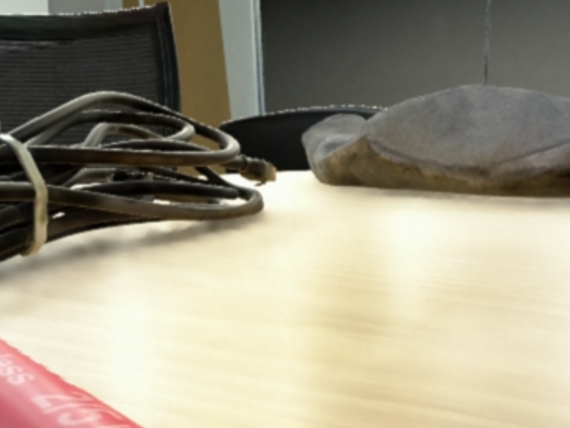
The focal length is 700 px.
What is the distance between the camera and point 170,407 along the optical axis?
106 mm

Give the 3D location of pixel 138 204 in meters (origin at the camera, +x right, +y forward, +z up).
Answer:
(-0.051, 0.244, 0.003)

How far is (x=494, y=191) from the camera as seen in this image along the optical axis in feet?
1.199

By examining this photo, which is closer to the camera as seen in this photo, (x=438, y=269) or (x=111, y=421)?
(x=111, y=421)

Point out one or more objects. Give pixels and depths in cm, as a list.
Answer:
- grey sweatshirt [348,150]: 41.2 cm

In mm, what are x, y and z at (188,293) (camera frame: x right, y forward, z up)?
(-25, 177, -20)

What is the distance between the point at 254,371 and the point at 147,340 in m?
0.029

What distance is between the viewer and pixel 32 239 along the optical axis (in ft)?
0.703

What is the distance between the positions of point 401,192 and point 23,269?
240 mm

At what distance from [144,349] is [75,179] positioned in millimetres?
161

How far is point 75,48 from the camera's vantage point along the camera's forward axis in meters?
1.054

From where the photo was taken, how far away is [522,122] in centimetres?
36.2

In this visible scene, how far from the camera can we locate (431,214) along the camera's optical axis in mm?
314

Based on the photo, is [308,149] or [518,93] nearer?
[518,93]

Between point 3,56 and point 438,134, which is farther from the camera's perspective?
point 3,56

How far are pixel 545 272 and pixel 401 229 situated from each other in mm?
82

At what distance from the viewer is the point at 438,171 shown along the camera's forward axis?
376 mm

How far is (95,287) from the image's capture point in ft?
0.605
